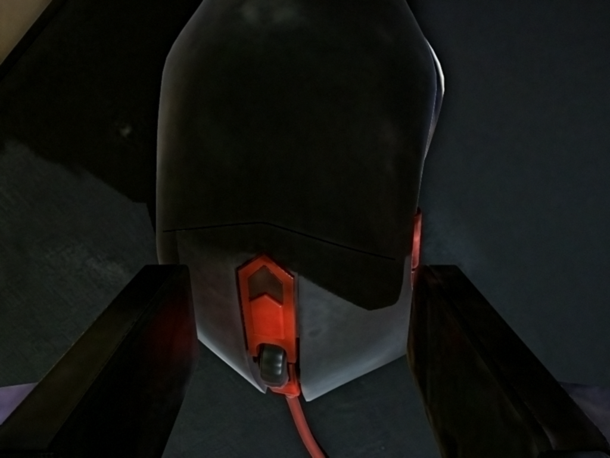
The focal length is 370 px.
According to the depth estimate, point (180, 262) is 8.4 cm from the camera.
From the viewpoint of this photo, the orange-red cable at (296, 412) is 13.0 cm away.
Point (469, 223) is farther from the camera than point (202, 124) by 3.3 cm.
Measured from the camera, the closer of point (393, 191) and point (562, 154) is point (393, 191).
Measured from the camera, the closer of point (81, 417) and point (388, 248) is point (81, 417).
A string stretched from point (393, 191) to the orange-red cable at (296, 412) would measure 9.6 cm.
